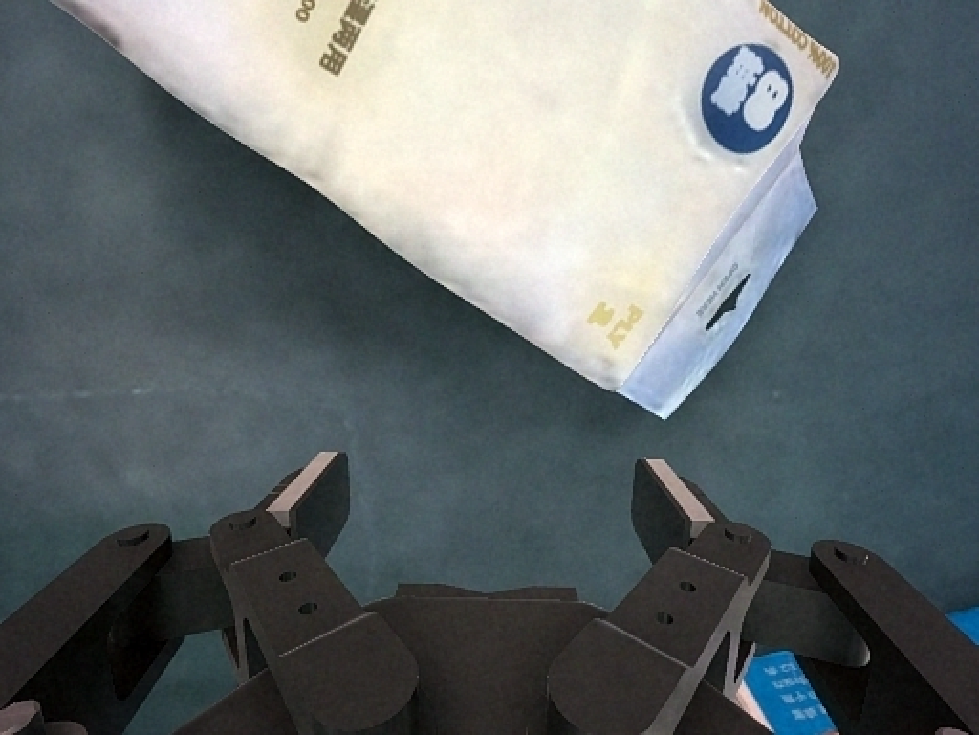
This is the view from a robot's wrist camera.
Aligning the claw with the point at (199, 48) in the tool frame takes 3 inches to the left and 5 inches up.
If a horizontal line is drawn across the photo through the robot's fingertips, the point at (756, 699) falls below it.
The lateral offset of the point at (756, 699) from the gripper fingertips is 5 inches to the right.
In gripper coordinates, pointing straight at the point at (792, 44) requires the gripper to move up.
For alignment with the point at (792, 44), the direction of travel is right.
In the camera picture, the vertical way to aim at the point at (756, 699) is down.
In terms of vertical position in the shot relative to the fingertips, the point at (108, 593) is further down.
